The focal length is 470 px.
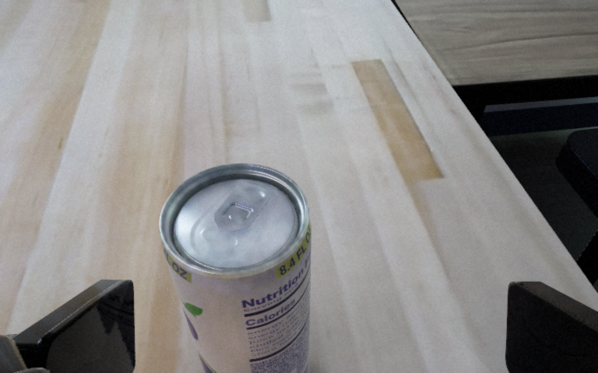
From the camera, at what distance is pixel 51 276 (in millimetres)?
304

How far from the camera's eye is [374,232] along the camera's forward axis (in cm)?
32.8

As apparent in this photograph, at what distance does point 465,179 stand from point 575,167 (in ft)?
0.27

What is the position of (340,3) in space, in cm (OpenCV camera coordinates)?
(5.4, -23.6, 60.0)

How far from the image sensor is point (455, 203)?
1.140 feet

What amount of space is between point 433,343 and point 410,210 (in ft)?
0.34

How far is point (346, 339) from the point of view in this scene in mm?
271

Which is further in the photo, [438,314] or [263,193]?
[438,314]

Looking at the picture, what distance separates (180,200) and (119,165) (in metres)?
0.23

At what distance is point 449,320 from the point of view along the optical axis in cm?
27.9

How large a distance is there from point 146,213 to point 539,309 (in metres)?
0.30

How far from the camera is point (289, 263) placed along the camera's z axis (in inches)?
5.99

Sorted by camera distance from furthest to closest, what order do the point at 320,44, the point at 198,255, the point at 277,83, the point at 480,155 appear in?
the point at 320,44, the point at 277,83, the point at 480,155, the point at 198,255

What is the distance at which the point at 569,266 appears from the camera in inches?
12.06

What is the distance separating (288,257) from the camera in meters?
0.15

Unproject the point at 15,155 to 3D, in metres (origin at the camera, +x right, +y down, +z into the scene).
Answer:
(-0.237, -0.026, 0.390)

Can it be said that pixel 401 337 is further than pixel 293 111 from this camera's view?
No

